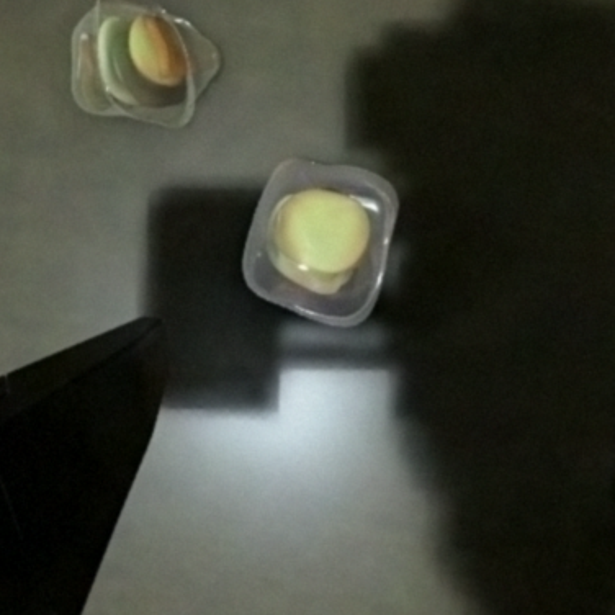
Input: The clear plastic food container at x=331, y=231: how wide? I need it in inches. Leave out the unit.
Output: 1.5
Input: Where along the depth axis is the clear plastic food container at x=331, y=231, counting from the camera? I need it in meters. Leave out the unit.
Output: 0.166
